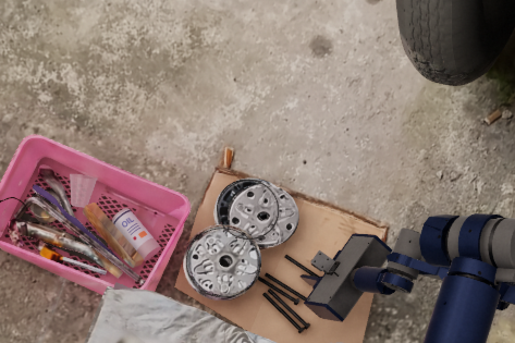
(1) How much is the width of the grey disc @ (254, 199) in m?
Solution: 0.13 metres
